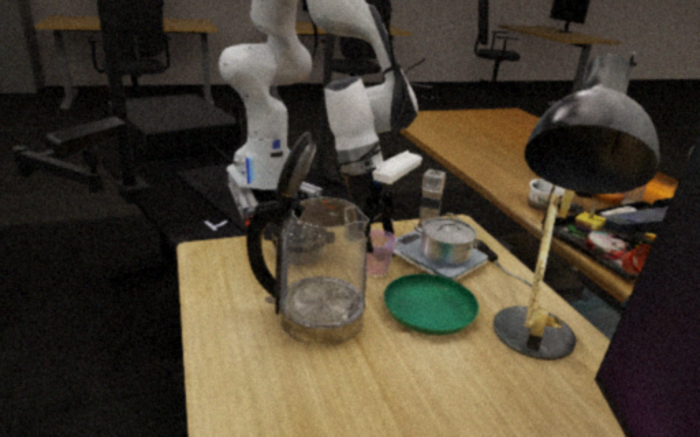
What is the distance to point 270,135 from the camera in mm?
1415

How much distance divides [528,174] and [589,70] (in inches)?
52.22

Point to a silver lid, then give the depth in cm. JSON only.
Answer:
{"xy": [438, 230], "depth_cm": 113.4}

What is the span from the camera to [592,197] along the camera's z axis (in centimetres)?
178.9

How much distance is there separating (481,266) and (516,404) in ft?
1.343

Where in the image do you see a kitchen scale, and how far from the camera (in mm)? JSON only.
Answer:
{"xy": [412, 250], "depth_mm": 1169}

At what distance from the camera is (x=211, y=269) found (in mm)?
1097

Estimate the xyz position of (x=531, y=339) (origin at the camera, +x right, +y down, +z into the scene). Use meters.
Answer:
(0.318, 0.212, 0.906)

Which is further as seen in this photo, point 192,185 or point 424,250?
point 192,185

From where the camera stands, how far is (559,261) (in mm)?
2306

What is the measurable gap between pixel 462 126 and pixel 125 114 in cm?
156.4

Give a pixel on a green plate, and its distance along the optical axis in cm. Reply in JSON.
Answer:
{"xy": [417, 295], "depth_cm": 105.2}

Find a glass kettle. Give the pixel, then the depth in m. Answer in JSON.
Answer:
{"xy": [319, 303], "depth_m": 0.862}

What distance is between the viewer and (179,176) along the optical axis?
166.0cm

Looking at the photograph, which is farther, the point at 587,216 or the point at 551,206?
the point at 587,216

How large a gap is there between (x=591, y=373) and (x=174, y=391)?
1432mm

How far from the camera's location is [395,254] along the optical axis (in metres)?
1.199

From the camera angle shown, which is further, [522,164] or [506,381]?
[522,164]

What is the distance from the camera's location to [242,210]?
1.402 meters

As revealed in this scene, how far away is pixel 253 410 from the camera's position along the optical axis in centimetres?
76.7

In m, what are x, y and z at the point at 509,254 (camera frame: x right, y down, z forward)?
(0.379, 0.086, 1.230)

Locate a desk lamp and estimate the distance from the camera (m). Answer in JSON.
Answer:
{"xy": [588, 138], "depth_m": 0.707}
